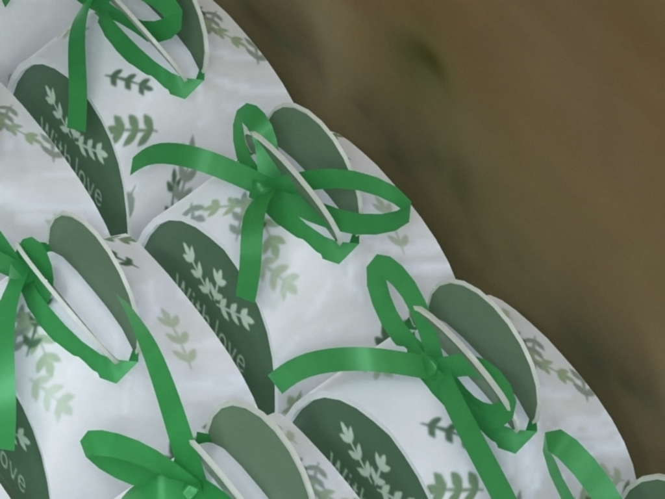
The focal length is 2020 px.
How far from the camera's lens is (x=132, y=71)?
1.914ft

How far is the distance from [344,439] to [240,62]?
12.6cm

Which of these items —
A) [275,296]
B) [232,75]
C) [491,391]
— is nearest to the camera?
[491,391]

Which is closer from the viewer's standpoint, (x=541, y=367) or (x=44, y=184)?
(x=541, y=367)

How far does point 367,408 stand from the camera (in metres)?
0.52

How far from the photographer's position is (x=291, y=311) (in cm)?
54.3

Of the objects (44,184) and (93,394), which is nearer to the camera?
(93,394)

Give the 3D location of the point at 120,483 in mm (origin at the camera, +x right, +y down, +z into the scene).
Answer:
(-55, 61, 529)

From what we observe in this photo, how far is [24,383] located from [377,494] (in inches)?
3.77

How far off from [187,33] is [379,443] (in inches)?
5.49

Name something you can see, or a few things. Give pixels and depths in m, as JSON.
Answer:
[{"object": "green white gift box", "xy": [604, 489], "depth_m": 0.468}]

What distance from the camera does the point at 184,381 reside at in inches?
20.81

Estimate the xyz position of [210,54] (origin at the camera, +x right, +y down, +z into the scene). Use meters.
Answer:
(-0.035, -0.057, 0.589)

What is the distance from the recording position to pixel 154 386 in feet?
1.58

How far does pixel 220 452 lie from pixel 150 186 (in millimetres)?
116

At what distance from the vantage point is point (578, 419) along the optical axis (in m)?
0.52

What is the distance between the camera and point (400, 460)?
0.51 metres

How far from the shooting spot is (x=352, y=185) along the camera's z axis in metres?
0.54
